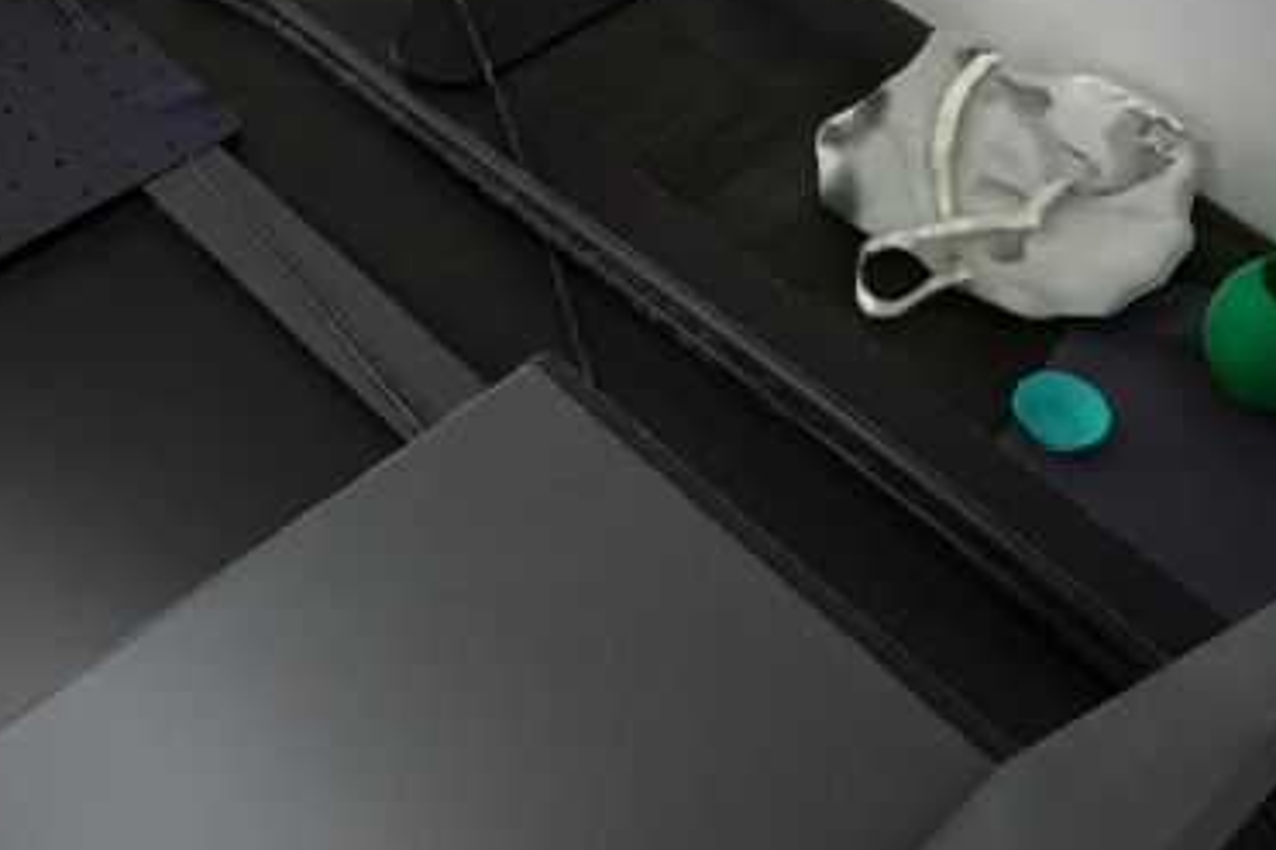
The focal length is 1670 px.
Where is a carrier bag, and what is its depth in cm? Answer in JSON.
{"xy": [1019, 239], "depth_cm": 181.8}
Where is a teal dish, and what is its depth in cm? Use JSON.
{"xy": [1043, 411], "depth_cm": 173.3}
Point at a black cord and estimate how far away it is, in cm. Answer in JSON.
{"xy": [603, 270], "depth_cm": 77.2}
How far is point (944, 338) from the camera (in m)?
1.82
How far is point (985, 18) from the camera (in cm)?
195.0
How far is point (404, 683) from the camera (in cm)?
52.8
